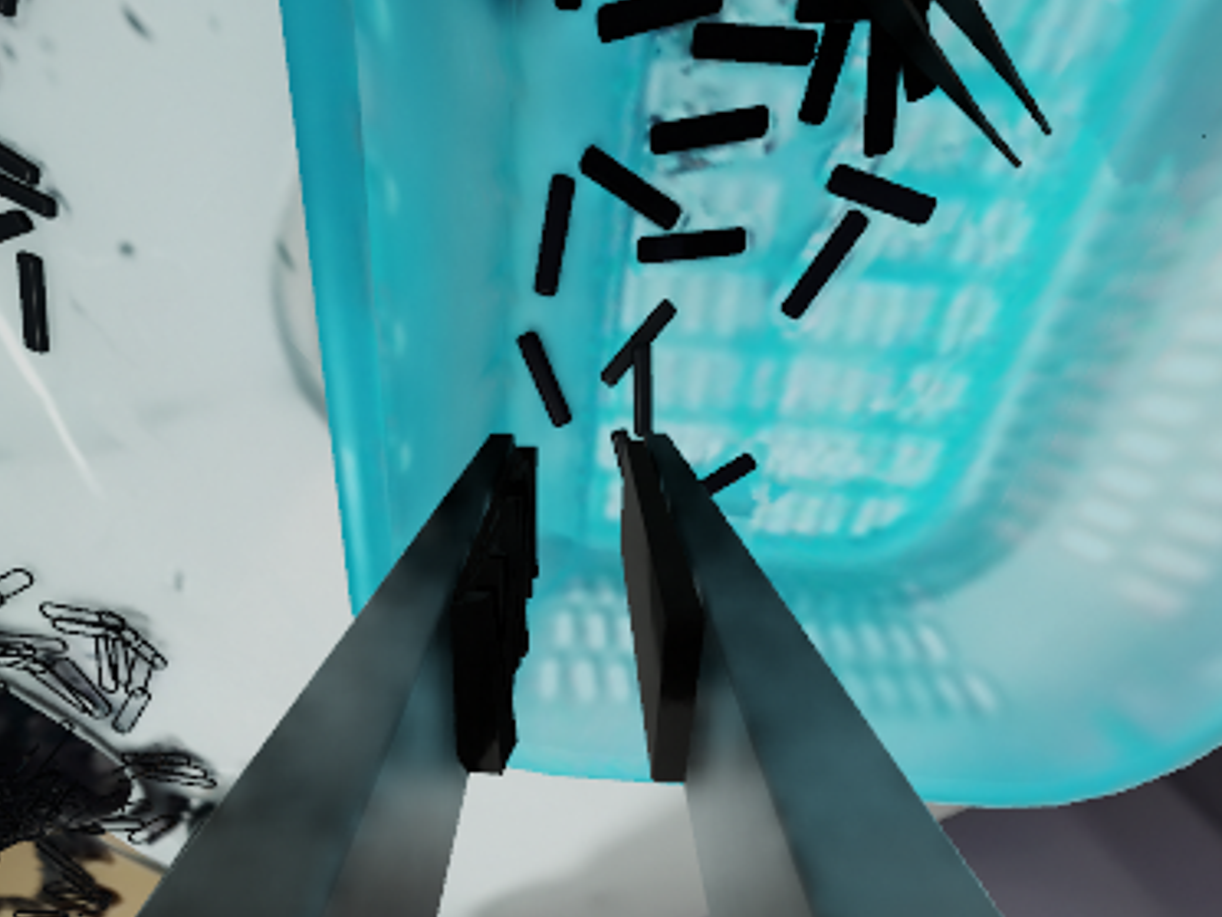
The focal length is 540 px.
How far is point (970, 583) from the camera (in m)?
0.165
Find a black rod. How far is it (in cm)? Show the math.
Location: (34, 277)
Edge pixels: (30, 253), (36, 350)
Size in the image = √((36 − 30)² + (350 − 253)²) = 97 px
Actual size ≈ 2.5 cm
Depth = focal length × actual size ÷ size in the image = 540 × 2.5 ÷ 97 = 13.9 cm
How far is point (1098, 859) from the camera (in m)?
0.210
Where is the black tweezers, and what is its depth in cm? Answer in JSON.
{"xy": [901, 18], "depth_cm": 10.1}
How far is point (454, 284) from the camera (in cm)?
10.8
